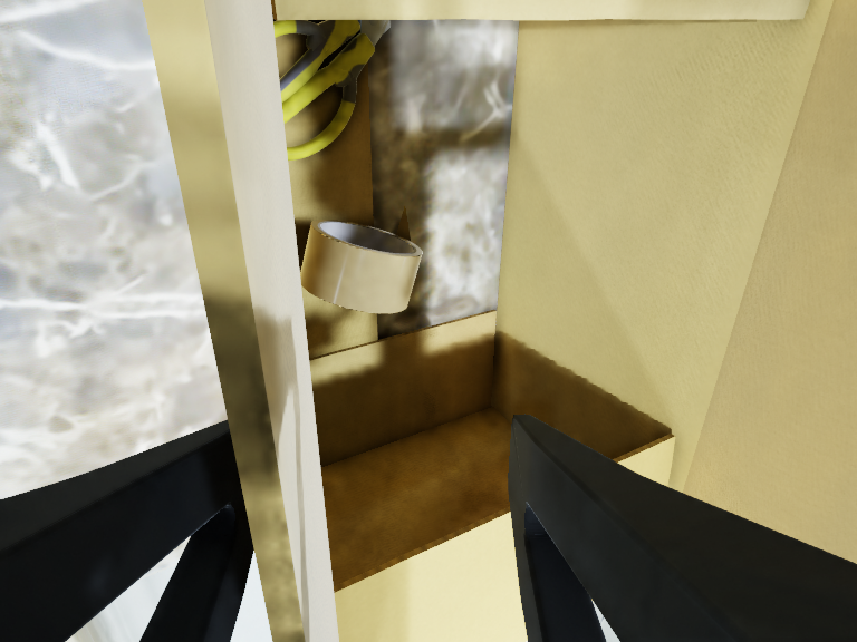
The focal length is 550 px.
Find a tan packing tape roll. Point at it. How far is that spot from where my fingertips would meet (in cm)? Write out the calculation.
Where the fingertips would meet: pixel (387, 448), depth ≈ 9.0 cm
Tan packing tape roll: pixel (336, 254), depth ≈ 40.6 cm
Forward = object depth - fingertip depth = 40.6 - 9.0 = 31.6 cm
Right of the fingertips ≈ -6.1 cm
Down from the fingertips ≈ -6.9 cm
Straight-line distance = sqrt(forward^2 + right^2 + down^2) = sqrt(31.6^2 + (-6.1)^2 + (-6.9)^2) = 32.9 cm
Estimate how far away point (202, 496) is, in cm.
6.5
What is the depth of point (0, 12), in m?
0.323
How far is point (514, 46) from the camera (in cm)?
49.1
